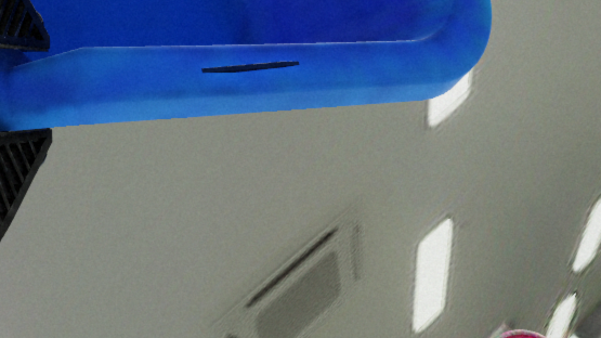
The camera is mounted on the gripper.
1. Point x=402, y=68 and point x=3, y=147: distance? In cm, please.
9.2 centimeters
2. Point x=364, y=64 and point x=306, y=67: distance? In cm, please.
1.6 centimeters
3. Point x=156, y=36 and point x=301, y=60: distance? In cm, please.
8.7 centimeters
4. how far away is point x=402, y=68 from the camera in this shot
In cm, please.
21.7 centimeters
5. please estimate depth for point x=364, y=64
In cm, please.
21.2 centimeters
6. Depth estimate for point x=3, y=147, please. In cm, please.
17.4 centimeters
